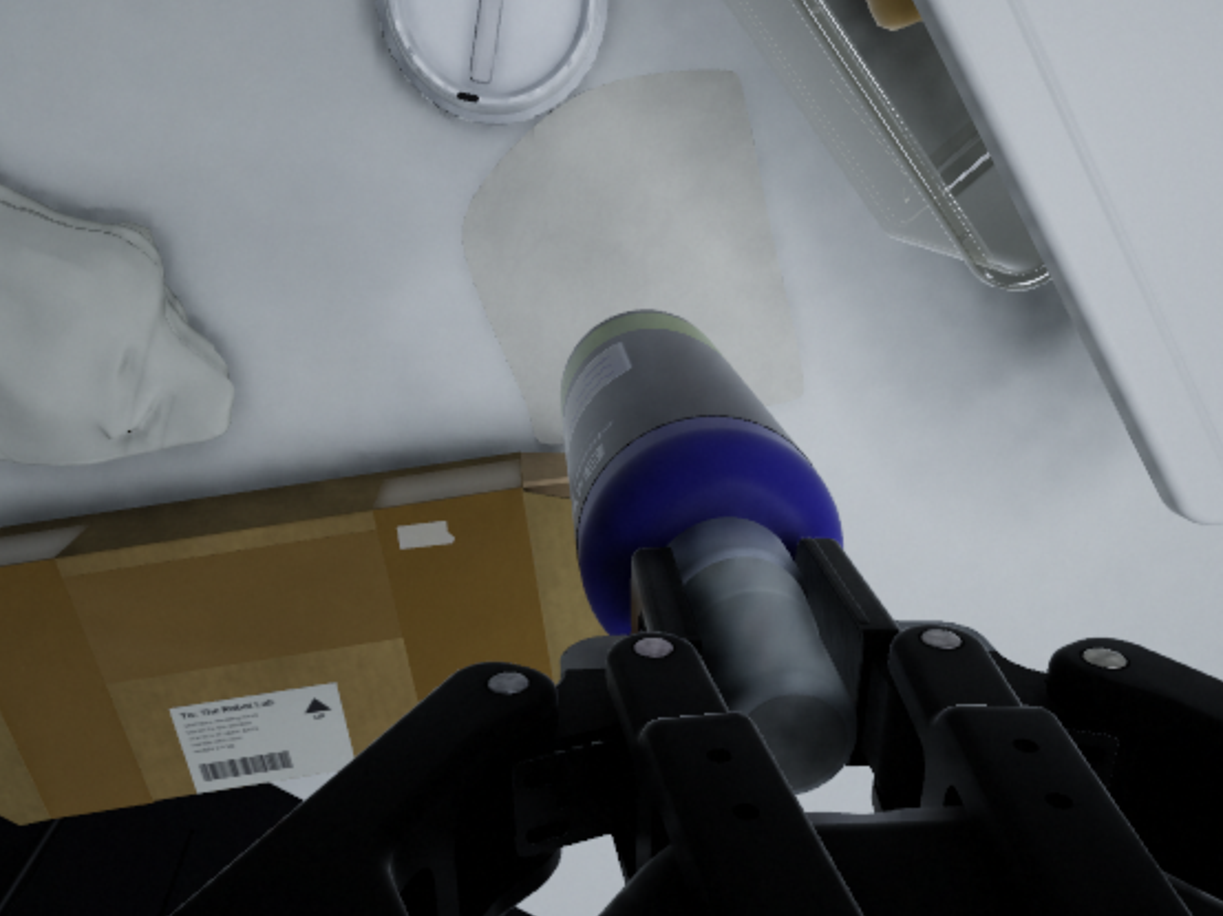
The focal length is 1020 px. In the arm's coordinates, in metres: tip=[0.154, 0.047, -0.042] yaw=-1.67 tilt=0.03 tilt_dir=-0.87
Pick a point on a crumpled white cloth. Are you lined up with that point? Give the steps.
Crumpled white cloth: pixel (36, 303)
Going straight down, the gripper lands at: (725, 584)
Offset right in the image: about -0.221 m
Offset up in the image: about 0.018 m
Image right, in the arm's axes = (cos(yaw), sin(yaw)) = (cos(-1.67), sin(-1.67)) = (-0.099, -0.995)
Image up, in the arm's axes = (-sin(yaw), cos(yaw)) = (0.995, -0.099)
Move = offset right * image right + offset up * image up = -0.221 * (-0.099, -0.995) + 0.018 * (0.995, -0.099) = (0.040, 0.218) m
Goal = tip + move = (0.154, 0.047) + (0.040, 0.218) = (0.194, 0.265) m
Length of the move = sqrt(0.040^2 + 0.218^2) = 0.222 m
Lined up (within 0.02 m)? 0.222 >= 0.02, so no
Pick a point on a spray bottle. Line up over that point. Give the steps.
Spray bottle: pixel (665, 427)
Going straight down, the gripper lands at: (725, 584)
Offset right in the image: about -0.008 m
Offset up in the image: about 0.023 m
Image right, in the arm's axes = (cos(yaw), sin(yaw)) = (cos(-1.67), sin(-1.67)) = (-0.099, -0.995)
Image up, in the arm's axes = (-sin(yaw), cos(yaw)) = (0.995, -0.099)
Move = offset right * image right + offset up * image up = -0.008 * (-0.099, -0.995) + 0.023 * (0.995, -0.099) = (0.024, 0.006) m
Goal = tip + move = (0.154, 0.047) + (0.024, 0.006) = (0.178, 0.053) m
Length of the move = sqrt(0.024^2 + 0.006^2) = 0.025 m
Lined up to begin with (within 0.02 m)? 0.025 >= 0.02, so no
